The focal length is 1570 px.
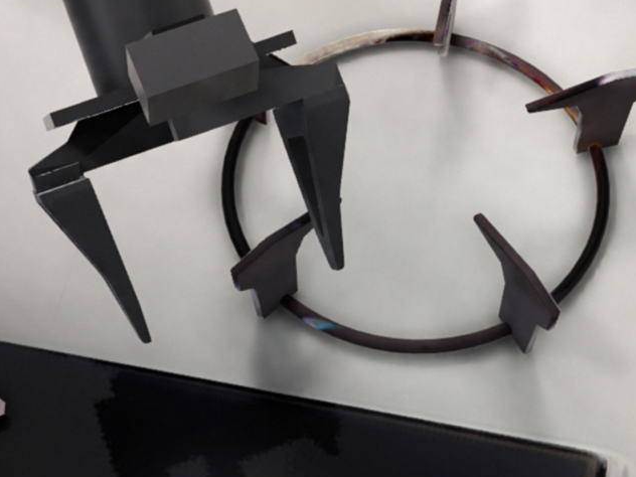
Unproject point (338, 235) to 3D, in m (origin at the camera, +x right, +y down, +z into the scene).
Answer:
(0.009, -0.001, 0.658)

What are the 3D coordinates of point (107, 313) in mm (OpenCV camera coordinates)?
(-103, 37, 772)

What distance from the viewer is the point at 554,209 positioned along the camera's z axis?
80.3 centimetres

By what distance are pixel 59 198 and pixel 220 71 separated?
9.8 centimetres

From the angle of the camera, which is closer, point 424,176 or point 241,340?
point 241,340

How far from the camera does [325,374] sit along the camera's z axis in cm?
75.4

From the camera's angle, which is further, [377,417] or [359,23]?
[359,23]

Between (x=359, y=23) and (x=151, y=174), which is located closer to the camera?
(x=151, y=174)

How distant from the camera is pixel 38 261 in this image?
78.7 centimetres

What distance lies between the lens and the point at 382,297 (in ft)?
2.547

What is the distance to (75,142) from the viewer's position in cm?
66.8

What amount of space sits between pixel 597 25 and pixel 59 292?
329 mm

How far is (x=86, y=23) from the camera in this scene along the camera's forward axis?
62.9 cm

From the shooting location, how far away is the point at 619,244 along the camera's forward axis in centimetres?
79.2

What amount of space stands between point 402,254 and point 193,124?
19.8 centimetres

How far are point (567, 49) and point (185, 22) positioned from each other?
0.348m

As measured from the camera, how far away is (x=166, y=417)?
737 millimetres
